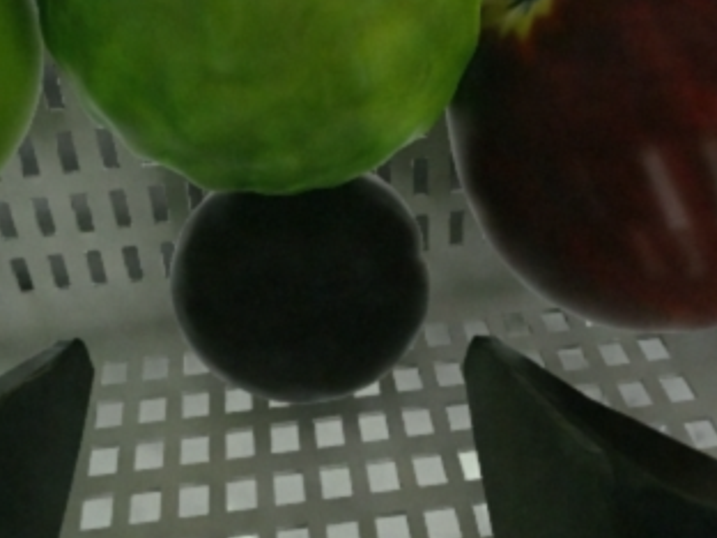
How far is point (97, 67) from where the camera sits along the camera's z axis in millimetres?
116

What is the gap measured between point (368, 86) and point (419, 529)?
0.309 ft

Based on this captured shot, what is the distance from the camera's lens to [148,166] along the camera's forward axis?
18.6 cm

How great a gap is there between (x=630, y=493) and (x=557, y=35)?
0.241 feet

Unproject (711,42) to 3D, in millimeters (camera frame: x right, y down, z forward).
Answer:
(54, -35, 120)

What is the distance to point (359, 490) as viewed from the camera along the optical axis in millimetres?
168

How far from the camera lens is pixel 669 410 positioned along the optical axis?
0.597 feet

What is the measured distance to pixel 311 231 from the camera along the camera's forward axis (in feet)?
0.492

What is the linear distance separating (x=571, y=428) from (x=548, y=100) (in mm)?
54

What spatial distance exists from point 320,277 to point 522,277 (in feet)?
0.139

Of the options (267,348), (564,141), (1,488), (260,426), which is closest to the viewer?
(1,488)

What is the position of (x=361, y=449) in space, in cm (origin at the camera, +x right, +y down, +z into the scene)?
(0.1, 4.1, 17.6)

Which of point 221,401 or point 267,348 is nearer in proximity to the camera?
point 267,348

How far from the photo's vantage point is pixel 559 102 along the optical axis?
12.6cm

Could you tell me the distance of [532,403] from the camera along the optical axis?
0.114 m

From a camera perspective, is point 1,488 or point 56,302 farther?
point 56,302

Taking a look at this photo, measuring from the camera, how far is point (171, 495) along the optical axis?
16.7 centimetres
